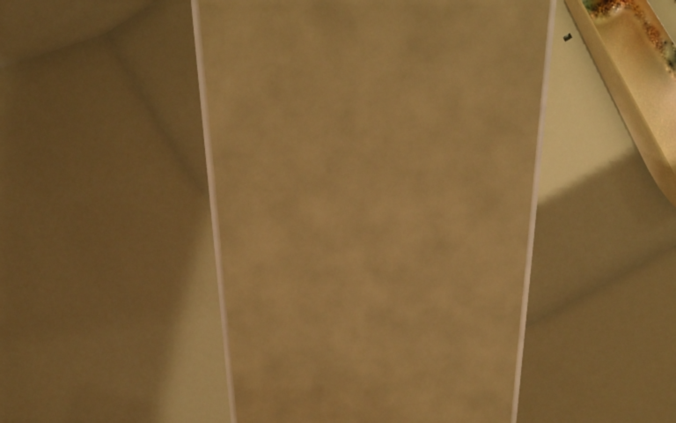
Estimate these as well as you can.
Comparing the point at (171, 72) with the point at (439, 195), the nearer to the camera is the point at (439, 195).
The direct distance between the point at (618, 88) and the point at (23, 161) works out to 22.1 cm.
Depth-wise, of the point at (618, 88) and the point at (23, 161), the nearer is the point at (23, 161).
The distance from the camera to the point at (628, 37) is 30.6 cm.
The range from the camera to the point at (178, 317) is 30.2 cm.
